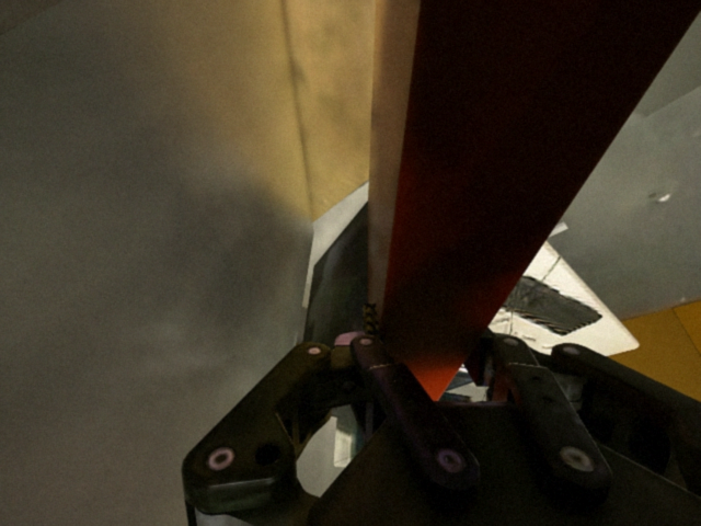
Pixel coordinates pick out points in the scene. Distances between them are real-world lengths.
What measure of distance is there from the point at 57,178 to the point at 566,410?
16.0cm

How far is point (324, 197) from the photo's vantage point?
57.4 centimetres

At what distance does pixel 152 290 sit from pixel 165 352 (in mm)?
34

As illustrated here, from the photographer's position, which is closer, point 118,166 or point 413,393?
point 413,393

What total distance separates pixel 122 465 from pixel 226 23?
10.23 inches

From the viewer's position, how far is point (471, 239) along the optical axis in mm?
83

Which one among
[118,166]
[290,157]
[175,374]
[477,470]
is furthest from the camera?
[290,157]

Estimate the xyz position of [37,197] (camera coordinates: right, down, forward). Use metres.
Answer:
(-0.094, -0.020, 0.099)

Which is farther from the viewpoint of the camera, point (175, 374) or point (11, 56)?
point (175, 374)

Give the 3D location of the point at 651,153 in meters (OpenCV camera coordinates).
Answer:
(1.310, -0.475, 1.440)

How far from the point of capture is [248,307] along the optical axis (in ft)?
0.937

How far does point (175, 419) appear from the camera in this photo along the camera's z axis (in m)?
0.179

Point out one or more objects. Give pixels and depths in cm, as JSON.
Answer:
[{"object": "keyboard", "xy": [527, 293], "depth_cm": 103.1}]

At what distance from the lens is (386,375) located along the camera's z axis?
9.3cm

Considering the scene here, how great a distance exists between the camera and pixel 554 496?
6.5 cm

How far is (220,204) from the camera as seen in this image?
224 millimetres

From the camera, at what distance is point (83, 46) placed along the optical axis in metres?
0.113

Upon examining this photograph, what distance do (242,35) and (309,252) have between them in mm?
378
